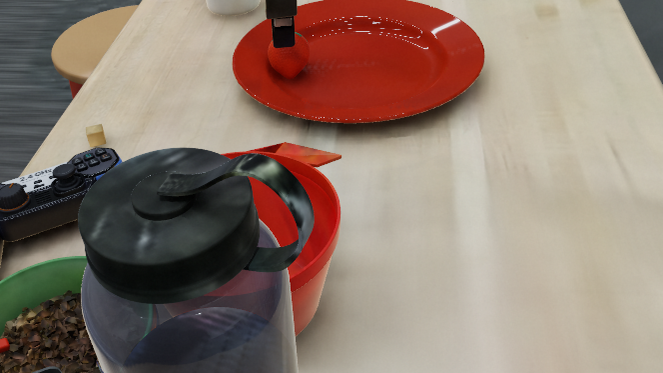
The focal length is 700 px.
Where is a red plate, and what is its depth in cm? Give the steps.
Position in the image: (352, 73)
Opposite edges: (232, 60), (485, 60)
Apparent span = 485 - 232 = 253 px
Real span: about 25.7 cm
Distance = focal length * real span / apparent span = 700 * 25.7 / 253 = 71.1 cm
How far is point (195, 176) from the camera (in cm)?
26.8
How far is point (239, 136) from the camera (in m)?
0.664
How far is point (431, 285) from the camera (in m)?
0.499
